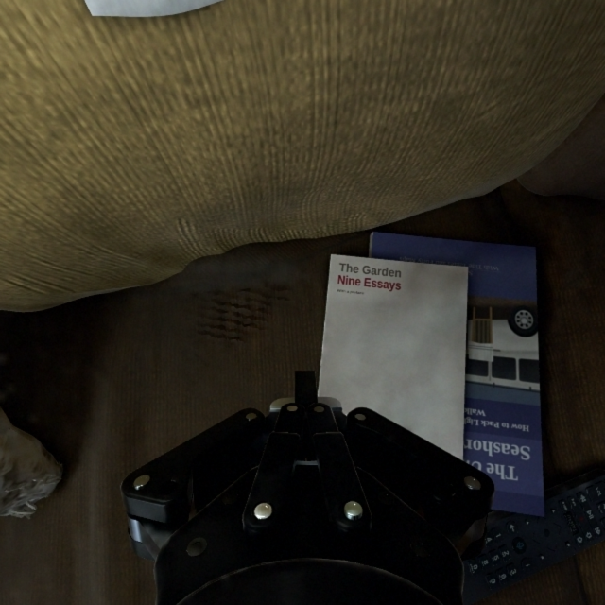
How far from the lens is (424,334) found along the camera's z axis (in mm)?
287

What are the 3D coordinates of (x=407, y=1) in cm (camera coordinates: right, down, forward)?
(3.5, -9.9, 10.7)

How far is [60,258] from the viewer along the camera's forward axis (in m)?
0.20

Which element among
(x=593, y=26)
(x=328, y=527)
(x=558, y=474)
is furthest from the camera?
(x=558, y=474)

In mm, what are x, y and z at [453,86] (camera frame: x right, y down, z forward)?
(63, -91, 138)

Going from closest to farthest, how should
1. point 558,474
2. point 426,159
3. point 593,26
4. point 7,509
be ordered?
1. point 593,26
2. point 426,159
3. point 7,509
4. point 558,474

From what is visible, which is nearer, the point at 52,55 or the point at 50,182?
the point at 52,55

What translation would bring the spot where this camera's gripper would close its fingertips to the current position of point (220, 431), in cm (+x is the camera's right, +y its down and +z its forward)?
(-3.5, 0.3, -6.2)

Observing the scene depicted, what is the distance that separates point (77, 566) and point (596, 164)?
52.9cm

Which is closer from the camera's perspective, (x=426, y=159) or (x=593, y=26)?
(x=593, y=26)

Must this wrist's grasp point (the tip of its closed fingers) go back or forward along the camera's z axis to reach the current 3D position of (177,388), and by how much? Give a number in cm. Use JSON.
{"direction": "forward", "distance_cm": 9.8}

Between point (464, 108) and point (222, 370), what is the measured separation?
255 millimetres

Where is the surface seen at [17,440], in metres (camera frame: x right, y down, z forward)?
(-0.227, 0.110, 0.261)

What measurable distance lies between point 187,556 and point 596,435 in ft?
1.21

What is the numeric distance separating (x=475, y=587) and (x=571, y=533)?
0.307 ft

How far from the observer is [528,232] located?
1.075 ft

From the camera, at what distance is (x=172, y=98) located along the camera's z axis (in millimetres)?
121

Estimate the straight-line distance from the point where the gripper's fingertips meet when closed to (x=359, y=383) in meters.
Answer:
0.10

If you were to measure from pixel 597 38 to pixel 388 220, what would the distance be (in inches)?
6.60

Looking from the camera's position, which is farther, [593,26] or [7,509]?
[7,509]

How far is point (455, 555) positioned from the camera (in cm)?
8.8

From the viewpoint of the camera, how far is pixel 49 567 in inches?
10.83

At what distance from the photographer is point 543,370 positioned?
0.30m

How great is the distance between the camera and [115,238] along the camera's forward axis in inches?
8.08

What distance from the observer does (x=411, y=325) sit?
289mm

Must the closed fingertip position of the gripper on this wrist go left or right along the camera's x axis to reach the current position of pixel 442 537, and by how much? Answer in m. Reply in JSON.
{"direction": "right", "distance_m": 0.038}

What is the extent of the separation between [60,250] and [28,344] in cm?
17.4
